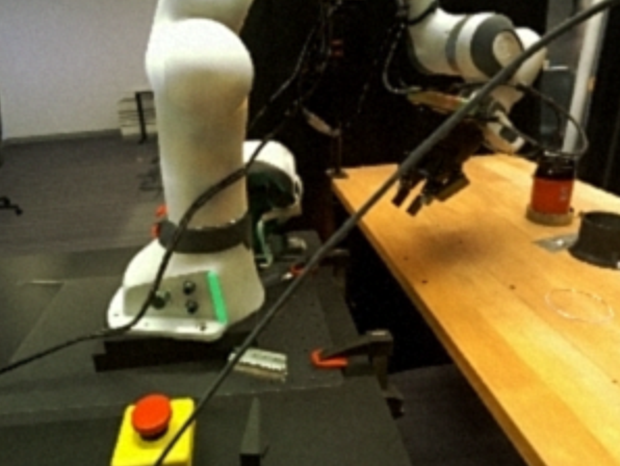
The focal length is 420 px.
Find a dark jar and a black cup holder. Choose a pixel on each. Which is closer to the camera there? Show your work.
Dark jar: pixel (560, 177), depth ≈ 83.4 cm
Black cup holder: pixel (591, 246), depth ≈ 72.8 cm
Compare the depths: 72.8 < 83.4
Answer: black cup holder
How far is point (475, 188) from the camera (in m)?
1.091
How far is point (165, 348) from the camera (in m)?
0.562
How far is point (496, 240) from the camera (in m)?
0.827
